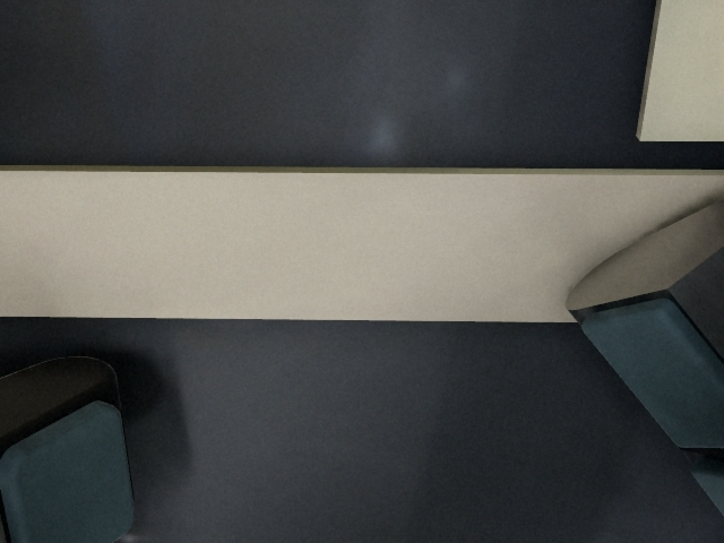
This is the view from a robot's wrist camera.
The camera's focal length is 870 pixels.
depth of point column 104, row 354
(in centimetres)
14.0 cm
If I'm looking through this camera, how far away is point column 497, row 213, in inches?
4.8 in
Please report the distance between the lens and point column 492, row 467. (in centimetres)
14.9 cm
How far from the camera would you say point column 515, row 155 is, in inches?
4.8 in
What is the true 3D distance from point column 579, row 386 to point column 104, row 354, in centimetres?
7.7 cm
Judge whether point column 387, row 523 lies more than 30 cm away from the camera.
no
